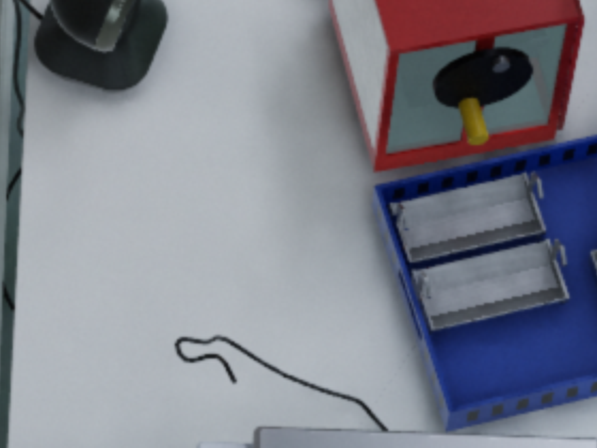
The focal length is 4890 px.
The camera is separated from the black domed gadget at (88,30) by 381 centimetres.
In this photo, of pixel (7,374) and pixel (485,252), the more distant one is pixel (7,374).
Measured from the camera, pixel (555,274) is 381 centimetres away.
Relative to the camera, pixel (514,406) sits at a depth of 376 centimetres.
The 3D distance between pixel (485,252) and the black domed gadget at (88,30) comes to 36 centimetres.
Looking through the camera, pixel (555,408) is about 378 centimetres away.
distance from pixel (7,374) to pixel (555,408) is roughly 95 centimetres
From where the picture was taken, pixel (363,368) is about 379 centimetres away.
